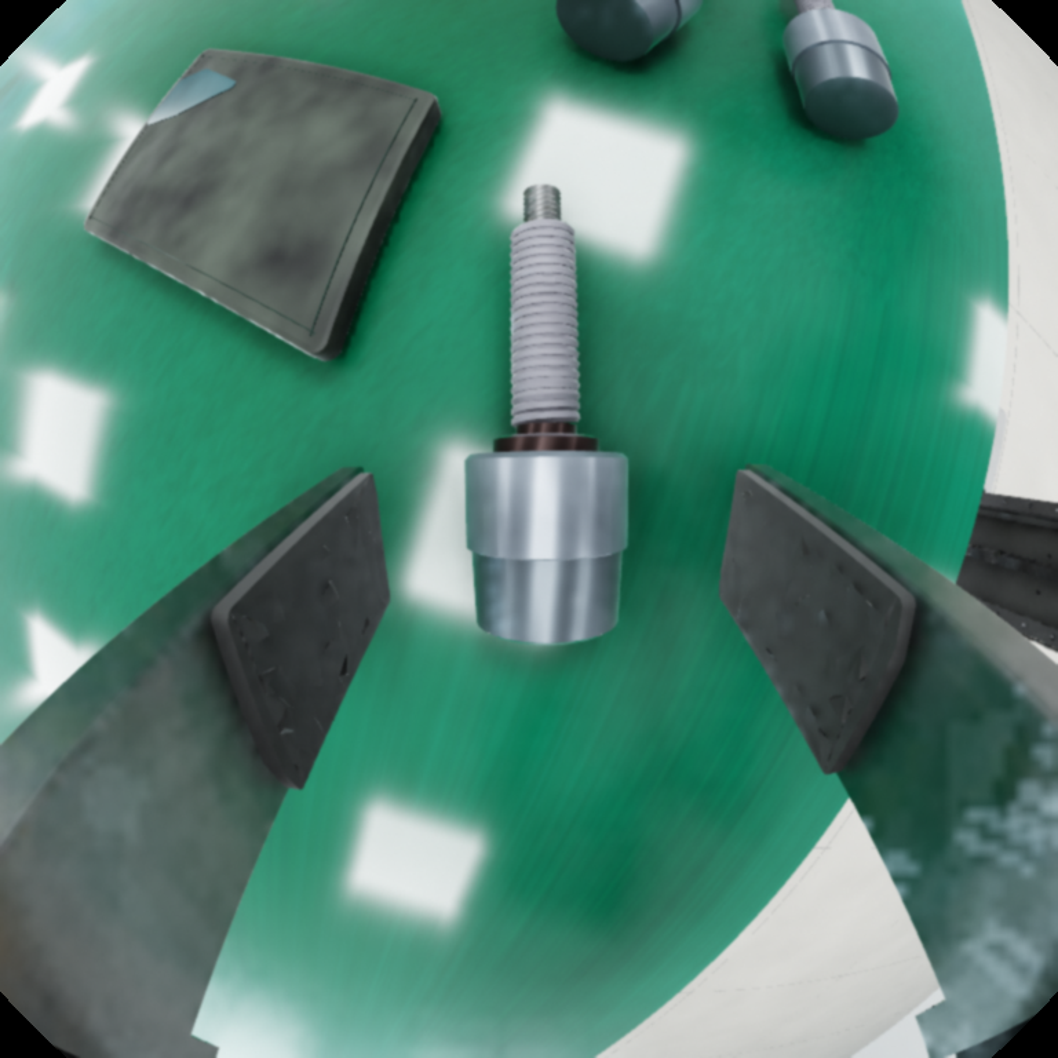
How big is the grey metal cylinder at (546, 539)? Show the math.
True size: about 4.0 cm
Endpoints: (546, 423), (546, 644)
Size in the image = 644 - 423 = 221 px
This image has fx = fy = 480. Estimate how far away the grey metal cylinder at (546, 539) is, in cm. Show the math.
Depth = focal length * true size / size in the image = 480 * 4.0 / 221 = 8.7 cm
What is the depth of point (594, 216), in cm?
10.2
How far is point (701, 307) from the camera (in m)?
0.104
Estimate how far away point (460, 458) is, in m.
0.111
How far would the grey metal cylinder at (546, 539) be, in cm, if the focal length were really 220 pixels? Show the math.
Depth = focal length * true size / size in the image = 220 * 4.0 / 221 = 4.0 cm
